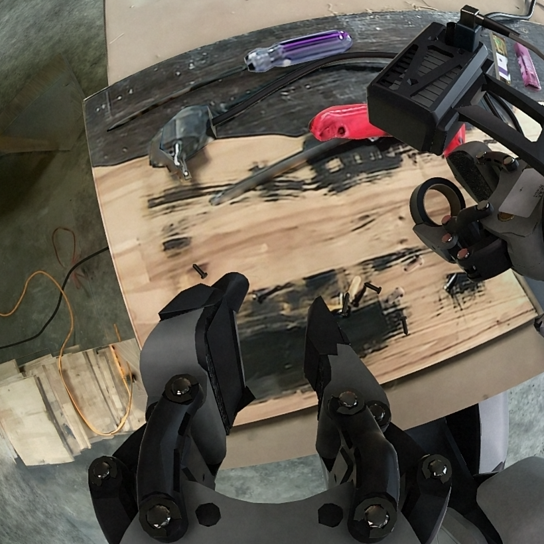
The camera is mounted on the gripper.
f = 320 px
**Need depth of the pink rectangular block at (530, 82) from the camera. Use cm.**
23.5 centimeters

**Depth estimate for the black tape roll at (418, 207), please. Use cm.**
23.4 centimeters

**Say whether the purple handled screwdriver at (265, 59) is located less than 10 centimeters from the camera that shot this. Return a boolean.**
false

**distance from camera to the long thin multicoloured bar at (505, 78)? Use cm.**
23.8 centimeters

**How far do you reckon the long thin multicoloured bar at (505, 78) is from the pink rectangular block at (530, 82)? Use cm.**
4.0 centimeters

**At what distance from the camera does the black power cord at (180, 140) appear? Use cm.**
23.3 centimeters

